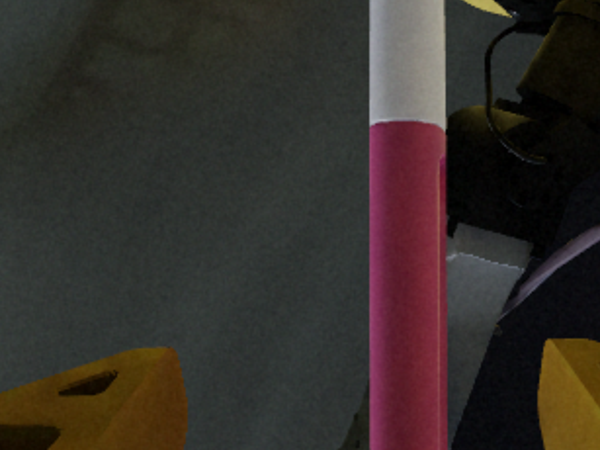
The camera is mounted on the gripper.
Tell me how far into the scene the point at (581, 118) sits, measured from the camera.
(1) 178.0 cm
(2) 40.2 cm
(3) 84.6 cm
(2) 40.2 cm

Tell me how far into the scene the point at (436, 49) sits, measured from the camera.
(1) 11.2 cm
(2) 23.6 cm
(1) 11.2 cm

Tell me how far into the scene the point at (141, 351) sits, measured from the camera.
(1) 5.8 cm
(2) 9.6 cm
(2) 9.6 cm

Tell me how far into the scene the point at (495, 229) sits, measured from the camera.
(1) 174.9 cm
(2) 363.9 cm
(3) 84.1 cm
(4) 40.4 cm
(4) 40.4 cm

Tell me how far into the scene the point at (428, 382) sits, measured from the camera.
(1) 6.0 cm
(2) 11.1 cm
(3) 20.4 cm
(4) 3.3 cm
(2) 11.1 cm

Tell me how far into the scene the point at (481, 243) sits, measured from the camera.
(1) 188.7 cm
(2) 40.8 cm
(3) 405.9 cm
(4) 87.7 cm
(2) 40.8 cm

